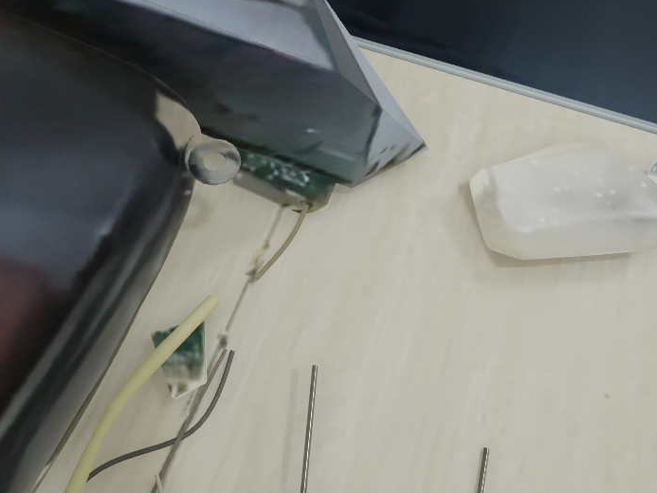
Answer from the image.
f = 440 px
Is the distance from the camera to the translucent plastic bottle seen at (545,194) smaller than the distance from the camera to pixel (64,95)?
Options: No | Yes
No
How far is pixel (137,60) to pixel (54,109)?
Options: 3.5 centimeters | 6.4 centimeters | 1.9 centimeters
6.4 centimeters
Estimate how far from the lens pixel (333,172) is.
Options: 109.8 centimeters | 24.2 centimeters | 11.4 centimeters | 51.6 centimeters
24.2 centimeters
